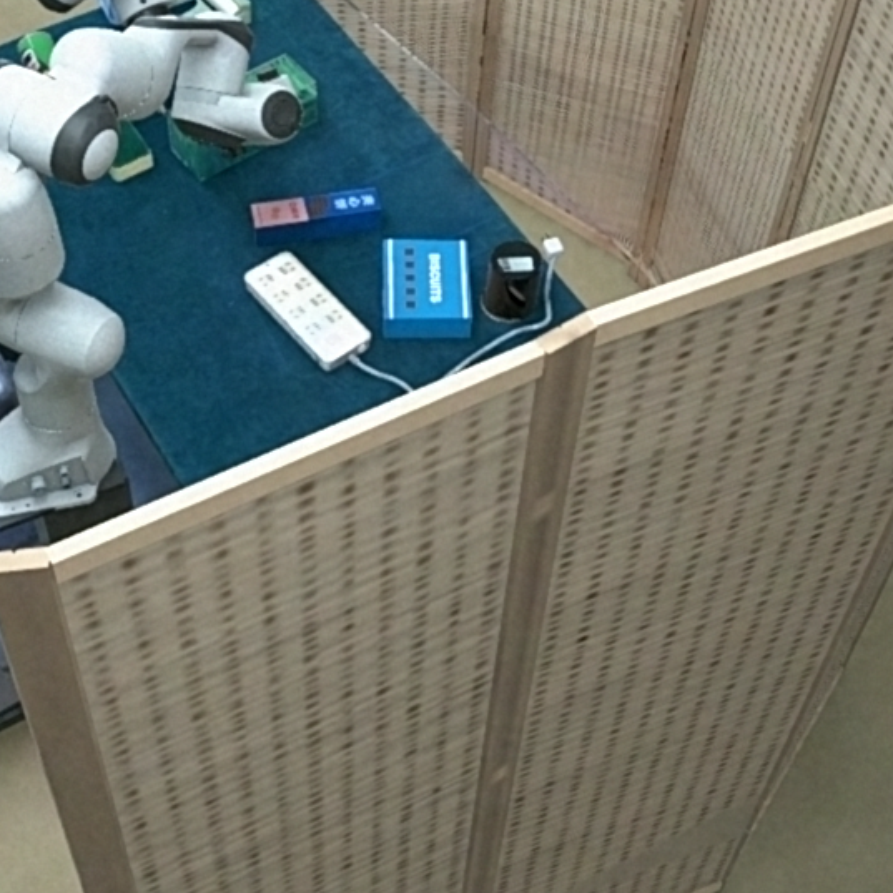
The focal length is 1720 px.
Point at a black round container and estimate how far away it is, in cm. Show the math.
Position in the image: (504, 301)
Endpoints: (507, 322), (517, 241)
Size in the image = √((517 - 507)² + (322 - 241)²) = 82 px
Actual size ≈ 13.0 cm
Distance from the camera = focal length × actual size / size in the image = 1720 × 13.0 / 82 = 272.7 cm
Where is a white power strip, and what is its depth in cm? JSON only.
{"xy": [335, 345], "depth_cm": 270.0}
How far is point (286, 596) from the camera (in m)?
1.548
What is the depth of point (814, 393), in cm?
168.6
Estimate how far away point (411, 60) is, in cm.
372.1
